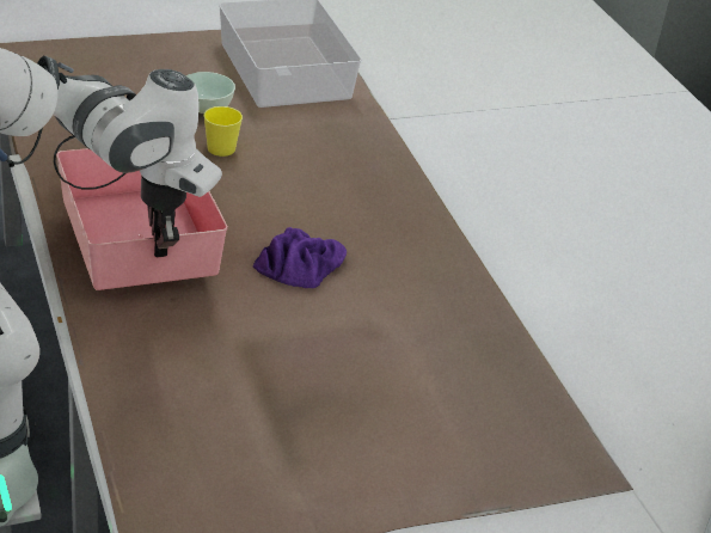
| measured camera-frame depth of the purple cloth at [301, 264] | 242 centimeters. |
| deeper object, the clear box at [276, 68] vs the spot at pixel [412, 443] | The clear box at [276, 68]. |
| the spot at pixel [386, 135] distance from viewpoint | 289 centimeters. |
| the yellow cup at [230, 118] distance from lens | 277 centimeters. |
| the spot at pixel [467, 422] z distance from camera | 219 centimeters. |
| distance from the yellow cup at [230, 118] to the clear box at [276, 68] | 18 centimeters. |
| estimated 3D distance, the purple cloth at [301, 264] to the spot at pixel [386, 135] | 56 centimeters. |
